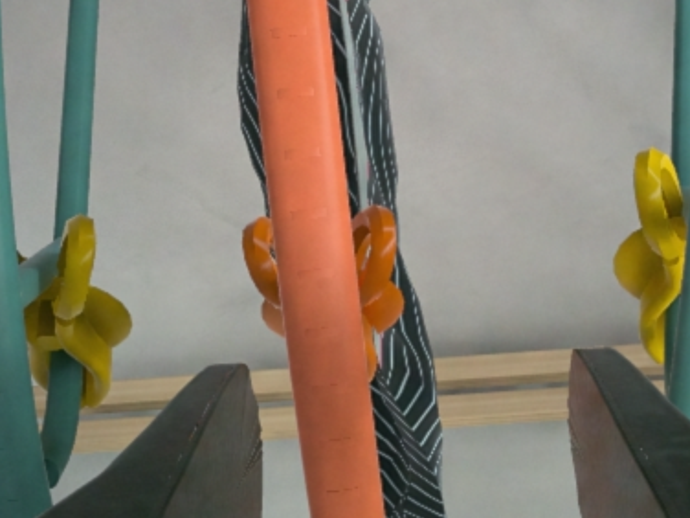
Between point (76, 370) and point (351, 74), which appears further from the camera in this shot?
point (351, 74)

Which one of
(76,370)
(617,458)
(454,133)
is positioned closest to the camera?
(617,458)

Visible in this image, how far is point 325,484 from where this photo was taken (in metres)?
0.19

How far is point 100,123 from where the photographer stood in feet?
2.44

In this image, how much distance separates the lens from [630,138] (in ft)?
2.35

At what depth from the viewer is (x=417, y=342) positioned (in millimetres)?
262

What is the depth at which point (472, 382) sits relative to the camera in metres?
0.61

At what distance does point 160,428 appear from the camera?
12.7 centimetres

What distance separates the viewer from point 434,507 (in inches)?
11.52

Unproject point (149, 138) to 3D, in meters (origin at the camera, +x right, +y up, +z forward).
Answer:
(-0.103, 0.064, 0.738)

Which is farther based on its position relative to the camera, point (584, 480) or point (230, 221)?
point (230, 221)

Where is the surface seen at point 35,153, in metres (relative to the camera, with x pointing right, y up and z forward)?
(-0.163, 0.056, 0.738)

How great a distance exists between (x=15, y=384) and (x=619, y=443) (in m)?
0.09

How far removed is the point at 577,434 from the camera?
0.15 m

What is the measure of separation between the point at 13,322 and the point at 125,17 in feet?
2.03

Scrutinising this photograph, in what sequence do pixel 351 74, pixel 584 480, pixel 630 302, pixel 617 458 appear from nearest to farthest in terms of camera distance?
pixel 617 458, pixel 584 480, pixel 351 74, pixel 630 302

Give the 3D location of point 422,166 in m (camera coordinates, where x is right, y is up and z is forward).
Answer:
(0.041, 0.048, 0.717)

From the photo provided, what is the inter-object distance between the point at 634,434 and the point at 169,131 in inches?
25.22

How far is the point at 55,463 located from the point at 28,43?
602 mm

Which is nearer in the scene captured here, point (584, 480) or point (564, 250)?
point (584, 480)

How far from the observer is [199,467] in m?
0.12

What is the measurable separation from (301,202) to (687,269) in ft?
0.16
